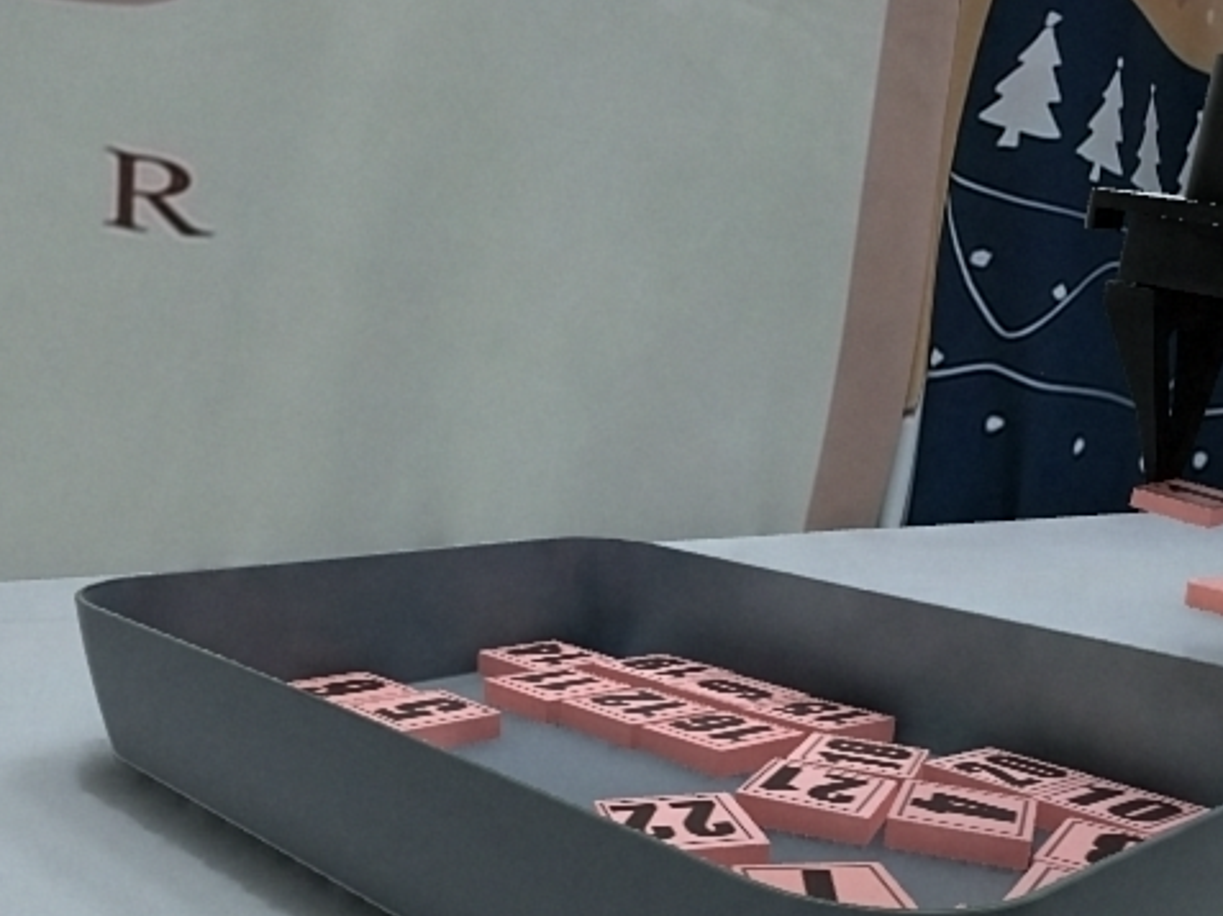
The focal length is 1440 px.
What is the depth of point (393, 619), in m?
0.422
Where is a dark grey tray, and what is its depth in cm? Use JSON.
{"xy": [506, 819], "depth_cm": 22.8}
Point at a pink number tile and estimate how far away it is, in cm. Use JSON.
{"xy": [1167, 501], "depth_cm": 49.0}
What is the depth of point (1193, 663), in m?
0.333
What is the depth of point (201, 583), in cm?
38.0
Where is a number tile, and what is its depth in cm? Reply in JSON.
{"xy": [521, 694], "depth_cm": 39.1}
